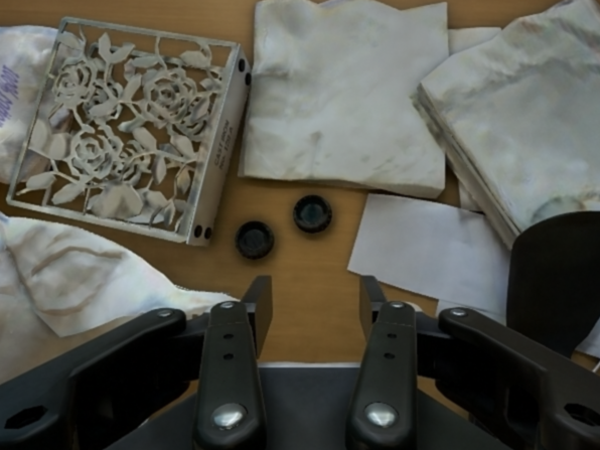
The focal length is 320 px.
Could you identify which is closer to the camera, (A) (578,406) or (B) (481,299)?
(A) (578,406)

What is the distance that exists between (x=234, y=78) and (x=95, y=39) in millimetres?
156

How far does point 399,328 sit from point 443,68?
9.59 inches

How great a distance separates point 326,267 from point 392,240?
0.189 feet

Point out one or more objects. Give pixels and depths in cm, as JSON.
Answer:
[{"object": "white folded cloth", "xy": [575, 99], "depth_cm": 23.5}, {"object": "black spatula", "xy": [574, 289], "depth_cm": 21.8}, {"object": "openwork rectangular holder", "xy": [197, 223], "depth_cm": 24.3}, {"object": "black disc", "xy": [313, 212], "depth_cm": 26.2}]

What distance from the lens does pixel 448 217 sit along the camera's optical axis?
9.83 inches

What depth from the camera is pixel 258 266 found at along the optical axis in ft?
0.876

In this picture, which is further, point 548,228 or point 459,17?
point 459,17

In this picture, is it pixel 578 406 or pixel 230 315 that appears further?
pixel 230 315

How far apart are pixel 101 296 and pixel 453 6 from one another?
1.202 ft

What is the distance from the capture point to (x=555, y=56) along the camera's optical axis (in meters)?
0.243

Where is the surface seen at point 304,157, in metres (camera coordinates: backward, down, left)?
(-0.264, -0.055, -0.005)

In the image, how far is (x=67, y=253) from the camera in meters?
0.241

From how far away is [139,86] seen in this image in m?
0.253

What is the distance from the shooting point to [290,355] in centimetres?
25.7

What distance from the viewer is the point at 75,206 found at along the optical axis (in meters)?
0.289

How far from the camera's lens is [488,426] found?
0.275 feet

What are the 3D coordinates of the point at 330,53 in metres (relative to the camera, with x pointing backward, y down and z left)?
(-0.258, -0.138, -0.026)
